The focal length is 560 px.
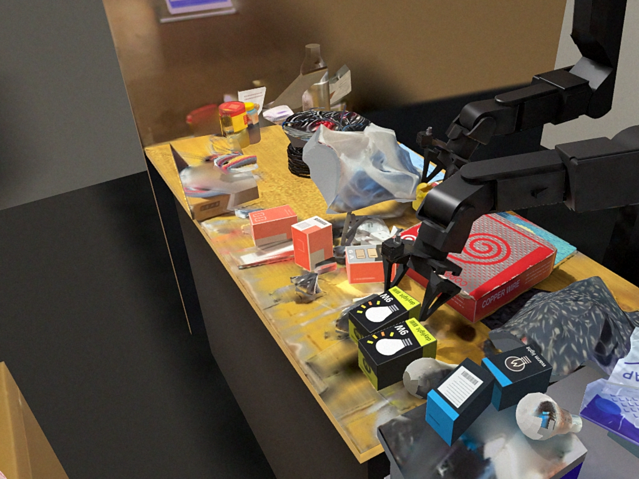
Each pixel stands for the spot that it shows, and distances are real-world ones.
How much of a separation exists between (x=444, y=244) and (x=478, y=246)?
0.674 ft

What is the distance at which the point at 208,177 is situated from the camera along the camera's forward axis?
1353mm

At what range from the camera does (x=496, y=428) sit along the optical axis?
75.0 centimetres

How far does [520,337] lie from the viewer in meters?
0.834

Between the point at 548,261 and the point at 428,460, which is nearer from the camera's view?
the point at 428,460

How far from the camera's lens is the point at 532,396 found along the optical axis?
72.2cm

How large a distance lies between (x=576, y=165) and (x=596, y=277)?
0.788ft

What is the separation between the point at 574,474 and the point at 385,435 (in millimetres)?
255

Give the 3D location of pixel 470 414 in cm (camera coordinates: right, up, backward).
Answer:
(19.8, -23.0, -73.6)

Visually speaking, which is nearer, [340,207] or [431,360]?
[431,360]

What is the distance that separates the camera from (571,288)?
3.050 feet

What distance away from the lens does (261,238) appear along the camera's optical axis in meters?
1.148

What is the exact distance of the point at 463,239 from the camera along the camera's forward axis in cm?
87.0

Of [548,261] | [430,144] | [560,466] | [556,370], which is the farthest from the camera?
[430,144]

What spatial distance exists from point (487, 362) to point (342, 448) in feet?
0.867

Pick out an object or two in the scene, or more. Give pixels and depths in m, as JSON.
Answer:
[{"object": "black blue bulb box", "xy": [519, 381], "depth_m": 0.749}, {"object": "black green bulb box", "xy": [405, 345], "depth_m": 0.834}, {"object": "white round bulb", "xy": [540, 410], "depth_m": 0.703}]

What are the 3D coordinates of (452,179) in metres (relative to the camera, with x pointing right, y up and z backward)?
(0.208, 0.094, -0.879)

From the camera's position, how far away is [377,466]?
79.4cm
